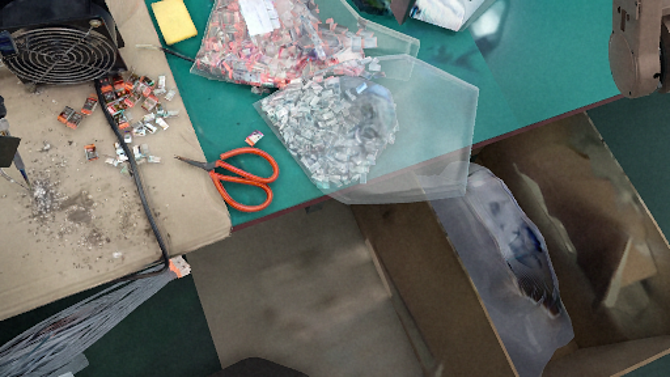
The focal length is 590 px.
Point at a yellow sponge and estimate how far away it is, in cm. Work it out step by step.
Location: (176, 32)
Endpoints: (158, 25), (188, 13)
Size in the image = √((188 − 158)² + (25 − 13)²) = 32 px
Actual size ≈ 4.1 cm
Distance = focal length × actual size ÷ size in the image = 590 × 4.1 ÷ 32 = 75.6 cm
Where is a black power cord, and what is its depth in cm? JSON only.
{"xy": [135, 173], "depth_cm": 67.1}
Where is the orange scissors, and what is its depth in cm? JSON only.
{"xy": [247, 181], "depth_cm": 69.4}
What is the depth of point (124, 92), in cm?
70.9
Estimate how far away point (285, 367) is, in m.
1.314
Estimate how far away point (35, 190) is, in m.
0.655
